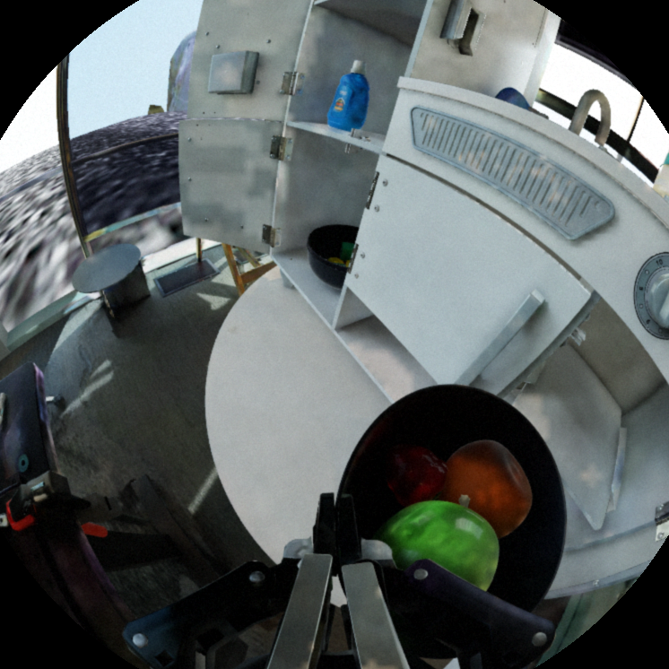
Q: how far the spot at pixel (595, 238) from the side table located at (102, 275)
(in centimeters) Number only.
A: 166.9
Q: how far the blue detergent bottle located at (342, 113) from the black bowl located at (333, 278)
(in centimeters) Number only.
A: 28.6
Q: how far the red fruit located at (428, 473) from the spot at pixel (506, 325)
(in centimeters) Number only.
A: 11.9
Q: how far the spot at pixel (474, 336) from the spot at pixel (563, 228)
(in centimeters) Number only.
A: 12.7
